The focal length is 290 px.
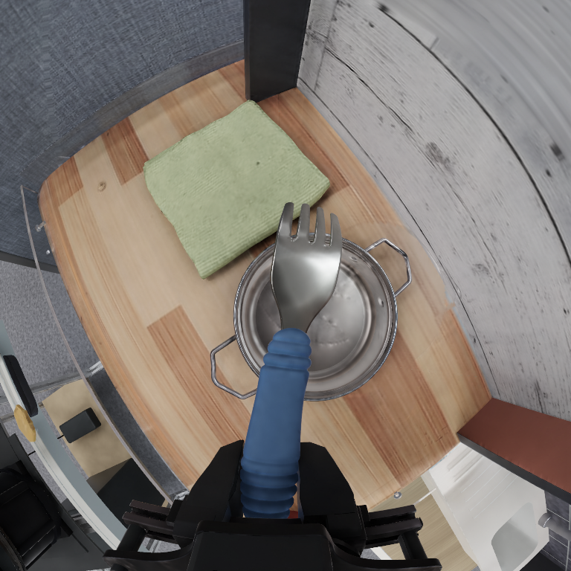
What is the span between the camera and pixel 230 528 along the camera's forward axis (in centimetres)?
4.4

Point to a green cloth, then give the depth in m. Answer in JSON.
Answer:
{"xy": [250, 189], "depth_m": 0.187}

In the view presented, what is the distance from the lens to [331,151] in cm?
20.6

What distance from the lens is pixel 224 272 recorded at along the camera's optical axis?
0.628 ft

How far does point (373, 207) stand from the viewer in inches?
8.02

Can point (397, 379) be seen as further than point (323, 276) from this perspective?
Yes

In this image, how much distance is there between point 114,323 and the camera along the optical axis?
18.2 cm

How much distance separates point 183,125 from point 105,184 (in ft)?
0.258

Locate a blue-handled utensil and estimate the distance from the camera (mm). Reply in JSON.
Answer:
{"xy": [269, 462], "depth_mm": 92}

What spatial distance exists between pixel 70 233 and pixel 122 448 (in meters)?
0.727

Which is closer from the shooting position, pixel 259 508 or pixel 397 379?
pixel 259 508

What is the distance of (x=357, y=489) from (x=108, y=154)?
1.106 ft

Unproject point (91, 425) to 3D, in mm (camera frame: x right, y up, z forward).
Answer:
(-528, -380, 599)

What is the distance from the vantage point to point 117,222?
0.621 feet

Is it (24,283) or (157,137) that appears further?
(24,283)

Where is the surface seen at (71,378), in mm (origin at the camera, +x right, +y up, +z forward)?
(-535, -233, 559)

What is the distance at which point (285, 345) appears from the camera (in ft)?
0.326

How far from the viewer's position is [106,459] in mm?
624

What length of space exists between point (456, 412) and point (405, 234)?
15.1 cm
